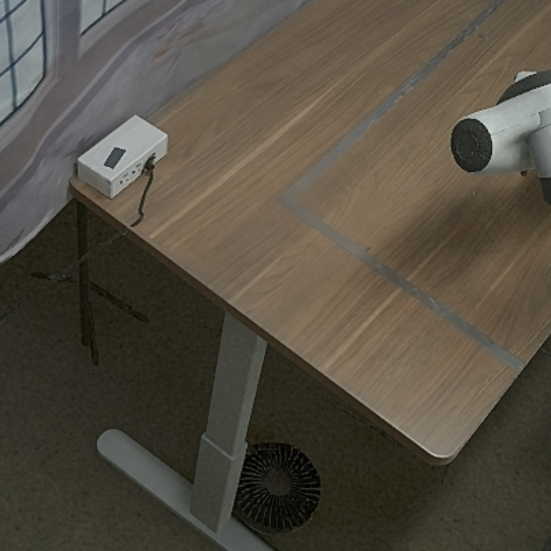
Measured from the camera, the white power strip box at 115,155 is 1.58 meters away.
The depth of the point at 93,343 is 2.31 meters.
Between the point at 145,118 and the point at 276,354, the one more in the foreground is the point at 145,118.
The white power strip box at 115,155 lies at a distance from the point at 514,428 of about 1.34 meters.
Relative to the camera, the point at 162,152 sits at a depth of 1.64 meters.
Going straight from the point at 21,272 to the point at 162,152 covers 1.03 meters.
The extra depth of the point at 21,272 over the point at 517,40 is 0.57 meters.
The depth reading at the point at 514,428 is 2.45 meters.
